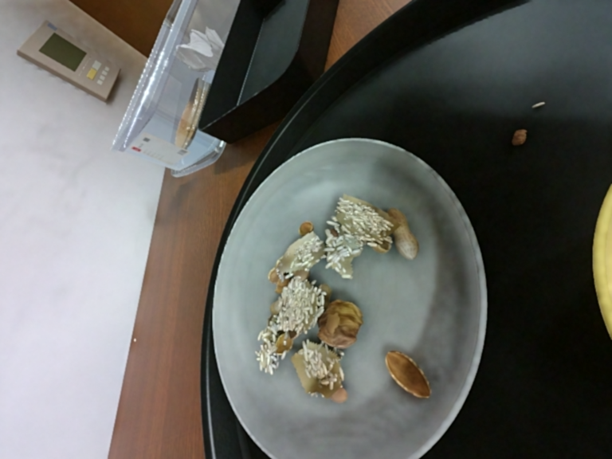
10 cm: is the food scraps at [308, 298] farther than that from the camera? True or false? True.
Judging by depth only, is the nut shell at [408, 373] nearer to the viewer than pixel [585, 294]? True or false? False.
What's the depth to pixel [229, 362]? Tell me briefly. The camera sees pixel [229, 362] at a depth of 16.8 cm.
Compare the depth of pixel [386, 136] and pixel [390, 214]; which is closer to the camera? Answer in a sentence. In the depth comparison of pixel [386, 136] and pixel [390, 214], the closer one is pixel [390, 214].
Tell me the distance from the camera to pixel [392, 413]. Tell me briefly. Looking through the camera, pixel [392, 413] is about 10.5 cm away.
camera to pixel [421, 34] longer than camera to pixel [433, 427]? True or false? True.
Estimate the distance that separates the food scraps at [308, 298] and the nut shell at [408, 373]. Answer in a sentence. The straight-line distance between the food scraps at [308, 298] and the nut shell at [408, 373] is 5.7 cm.
